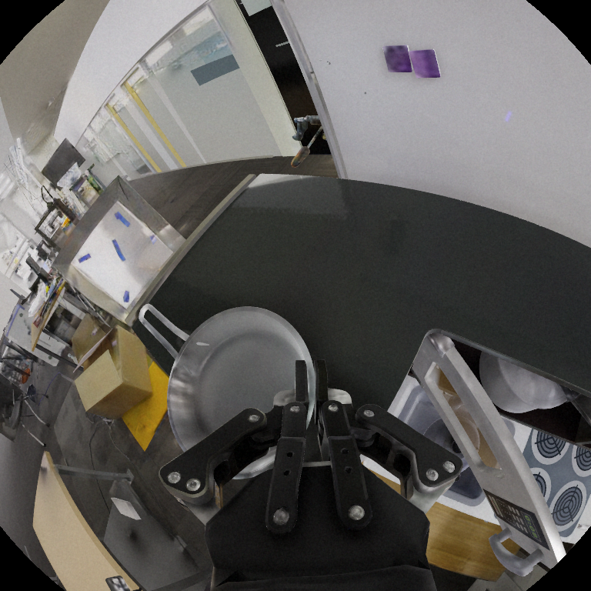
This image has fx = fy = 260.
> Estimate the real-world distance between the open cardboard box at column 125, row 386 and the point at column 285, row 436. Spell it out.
Seventy-nine inches.
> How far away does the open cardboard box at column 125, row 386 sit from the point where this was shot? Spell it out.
Sixty inches.
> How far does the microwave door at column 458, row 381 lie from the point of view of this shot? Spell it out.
Six inches.
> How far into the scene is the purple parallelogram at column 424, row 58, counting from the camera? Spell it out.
Nine inches.
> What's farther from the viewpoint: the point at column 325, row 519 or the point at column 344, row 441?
The point at column 344, row 441.
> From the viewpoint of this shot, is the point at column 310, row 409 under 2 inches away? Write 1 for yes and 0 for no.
0
